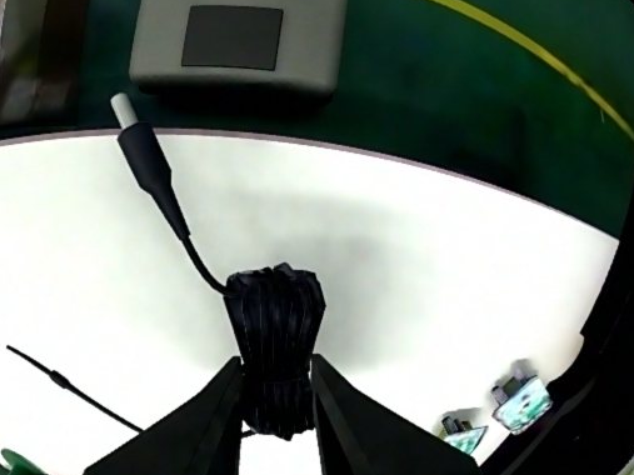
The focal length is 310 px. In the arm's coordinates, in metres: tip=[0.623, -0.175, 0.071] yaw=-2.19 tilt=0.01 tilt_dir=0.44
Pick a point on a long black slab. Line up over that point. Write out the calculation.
Long black slab: pixel (623, 260)
Where the gripper would land: (276, 336)
Gap right in the image ≈ 0.233 m
Gap up in the image ≈ 0.037 m
Image right, in the arm's axes = (cos(yaw), sin(yaw)) = (cos(-2.19), sin(-2.19)) = (-0.580, -0.814)
Image up, in the arm's axes = (-sin(yaw), cos(yaw)) = (0.814, -0.580)
Move = gap right × image right + gap up × image up = 0.233 × (-0.580, -0.814) + 0.037 × (0.814, -0.580) = (-0.105, -0.211) m
New position = tip + move = (0.623, -0.175) + (-0.105, -0.211) = (0.518, -0.386) m
Distance to move = √((-0.105)² + (-0.211)²) = 0.236 m
Lined up before the move (within 0.02 m)? 0.236 ≥ 0.02, so no
